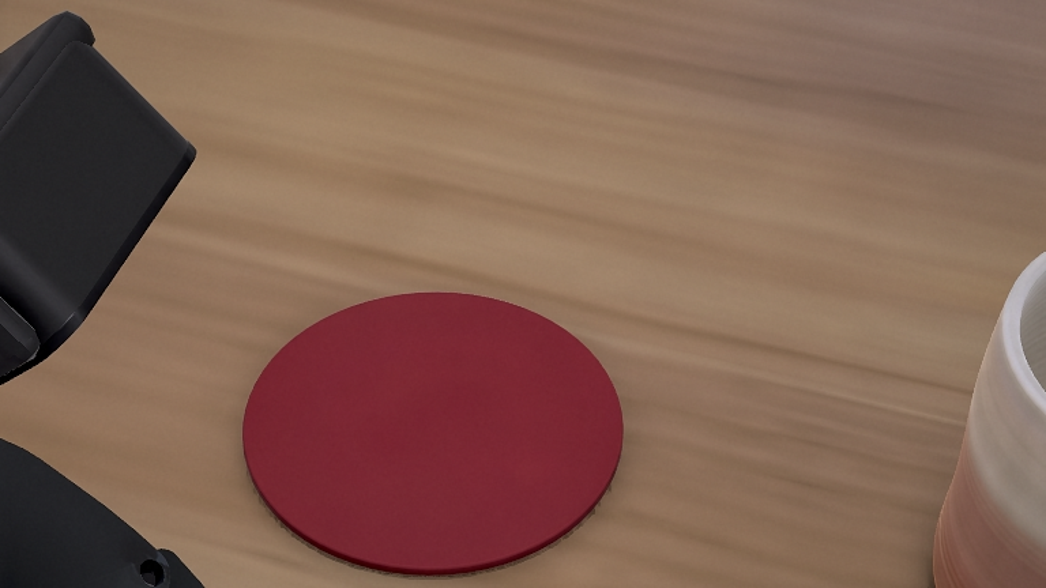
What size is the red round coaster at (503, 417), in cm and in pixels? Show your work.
True size ≈ 9.0 cm
Edges: (242, 433), (623, 433)
Size in pixels = 623 - 242 = 381 px
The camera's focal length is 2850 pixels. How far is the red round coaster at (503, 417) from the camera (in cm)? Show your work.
Depth = focal length × true size / size in pixels = 2850 × 9.0 / 381 = 67.3 cm
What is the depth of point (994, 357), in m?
0.59
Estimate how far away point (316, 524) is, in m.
0.65
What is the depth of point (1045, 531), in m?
0.58
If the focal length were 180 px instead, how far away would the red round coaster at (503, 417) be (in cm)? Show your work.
Depth = focal length × true size / size in pixels = 180 × 9.0 / 381 = 4.3 cm
